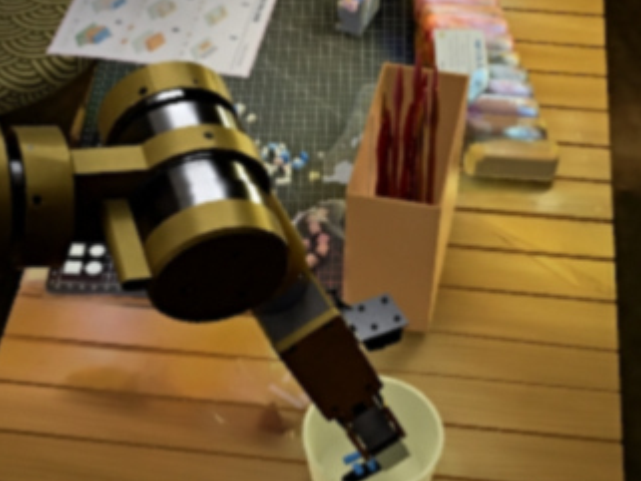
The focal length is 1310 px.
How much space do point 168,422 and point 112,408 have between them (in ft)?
0.15

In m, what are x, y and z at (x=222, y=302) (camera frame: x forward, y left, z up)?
(0.559, 0.042, -0.027)

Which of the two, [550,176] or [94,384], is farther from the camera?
[550,176]

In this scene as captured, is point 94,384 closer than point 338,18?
Yes

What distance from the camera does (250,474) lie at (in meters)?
0.94

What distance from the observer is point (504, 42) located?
1210 millimetres

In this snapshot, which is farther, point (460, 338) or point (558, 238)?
point (558, 238)

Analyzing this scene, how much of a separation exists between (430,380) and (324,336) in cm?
30.5

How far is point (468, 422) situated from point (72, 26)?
575 mm

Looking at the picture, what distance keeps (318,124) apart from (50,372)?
0.34 m

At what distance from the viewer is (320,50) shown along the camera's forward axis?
1.25m

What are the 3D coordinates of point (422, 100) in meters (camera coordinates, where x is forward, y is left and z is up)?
(0.935, -0.072, 0.099)

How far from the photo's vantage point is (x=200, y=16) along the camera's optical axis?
50.30 inches

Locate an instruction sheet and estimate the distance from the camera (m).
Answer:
(178, 22), 1.271 m

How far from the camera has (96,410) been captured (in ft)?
3.19

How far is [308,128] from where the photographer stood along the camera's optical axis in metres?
1.17

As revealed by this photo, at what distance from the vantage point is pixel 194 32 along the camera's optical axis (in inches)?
49.65

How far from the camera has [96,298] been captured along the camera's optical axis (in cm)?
104.7
